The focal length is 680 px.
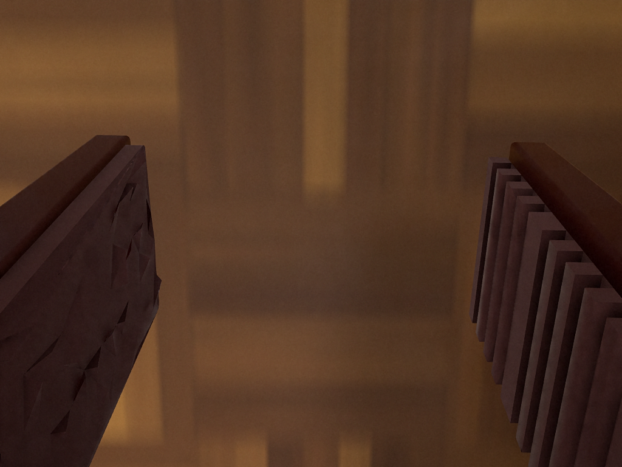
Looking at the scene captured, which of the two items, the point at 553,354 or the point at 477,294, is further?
the point at 477,294

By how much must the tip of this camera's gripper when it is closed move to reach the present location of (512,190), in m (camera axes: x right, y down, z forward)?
(0.019, -0.004, -0.015)

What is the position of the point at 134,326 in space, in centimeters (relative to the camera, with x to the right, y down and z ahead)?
(-1.9, 1.0, 7.2)

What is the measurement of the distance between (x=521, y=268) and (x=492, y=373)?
0.049 ft

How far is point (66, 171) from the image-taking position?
2.54 inches

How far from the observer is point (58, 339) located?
51mm

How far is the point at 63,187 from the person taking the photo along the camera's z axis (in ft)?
0.20

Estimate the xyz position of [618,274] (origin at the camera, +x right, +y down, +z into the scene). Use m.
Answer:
(0.022, 0.003, 0.049)

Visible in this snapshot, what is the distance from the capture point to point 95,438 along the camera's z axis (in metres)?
0.06

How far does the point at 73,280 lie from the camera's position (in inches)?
2.09

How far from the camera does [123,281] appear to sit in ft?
0.21

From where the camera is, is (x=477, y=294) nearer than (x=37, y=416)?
No

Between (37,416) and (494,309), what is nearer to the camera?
(37,416)

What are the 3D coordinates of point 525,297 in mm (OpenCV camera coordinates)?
(19, 6, 60)

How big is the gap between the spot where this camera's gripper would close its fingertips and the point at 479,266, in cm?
1.9

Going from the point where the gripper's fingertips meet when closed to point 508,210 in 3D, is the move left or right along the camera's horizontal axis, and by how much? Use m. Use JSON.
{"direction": "right", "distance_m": 0.018}

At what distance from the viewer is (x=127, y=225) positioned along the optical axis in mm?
68

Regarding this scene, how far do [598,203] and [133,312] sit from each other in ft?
0.15

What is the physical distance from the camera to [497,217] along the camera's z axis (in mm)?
71

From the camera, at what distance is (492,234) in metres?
0.07
